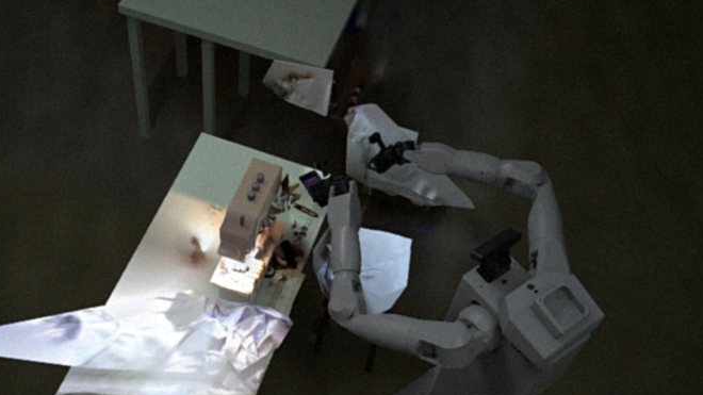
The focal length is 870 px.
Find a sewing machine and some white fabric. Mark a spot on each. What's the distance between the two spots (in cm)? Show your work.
Sewing machine: pixel (256, 192), depth ~ 282.3 cm
White fabric: pixel (246, 344), depth ~ 287.1 cm
Offset across the image ~ 49.5 cm
Depth offset = 287.1 - 282.3 = 4.8 cm
Straight-line distance = sqrt(offset across the image**2 + depth offset**2) = sqrt(49.5**2 + 4.8**2) = 49.7 cm
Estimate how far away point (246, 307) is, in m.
2.921
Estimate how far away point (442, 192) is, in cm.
389.3
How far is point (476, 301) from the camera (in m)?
2.708
